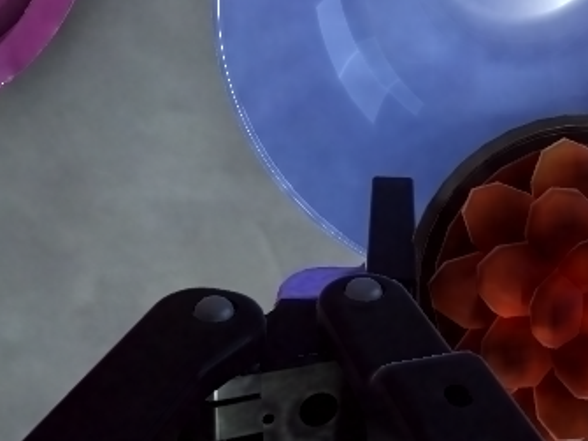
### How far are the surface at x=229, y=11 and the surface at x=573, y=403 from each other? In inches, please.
4.9 inches

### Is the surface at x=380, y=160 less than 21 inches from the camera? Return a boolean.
true

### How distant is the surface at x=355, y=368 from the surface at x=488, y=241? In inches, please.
1.3 inches

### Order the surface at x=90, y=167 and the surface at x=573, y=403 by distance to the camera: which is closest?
the surface at x=573, y=403

